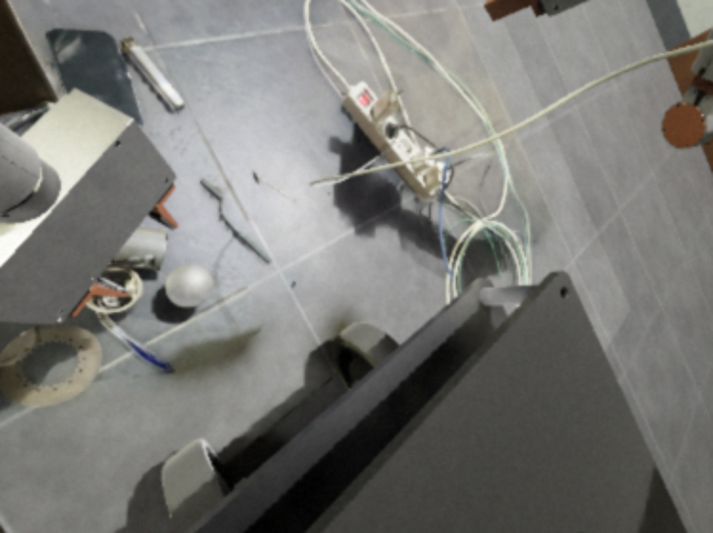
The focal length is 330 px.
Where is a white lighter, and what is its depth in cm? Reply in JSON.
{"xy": [143, 65], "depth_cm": 49.1}
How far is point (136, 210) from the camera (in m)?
0.265
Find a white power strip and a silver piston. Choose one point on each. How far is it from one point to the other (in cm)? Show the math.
White power strip: at (361, 115), depth ≈ 66.8 cm
Silver piston: at (191, 294), depth ≈ 43.3 cm
Offset in the image plane ≈ 39.2 cm
Depth offset = 66.8 - 43.3 = 23.5 cm
Straight-line distance = sqrt(offset in the image plane^2 + depth offset^2) = sqrt(39.2^2 + 23.5^2) = 45.7 cm
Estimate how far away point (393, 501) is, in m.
0.192
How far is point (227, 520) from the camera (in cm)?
22.7
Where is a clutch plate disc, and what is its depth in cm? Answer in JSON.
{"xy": [8, 364], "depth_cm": 38.6}
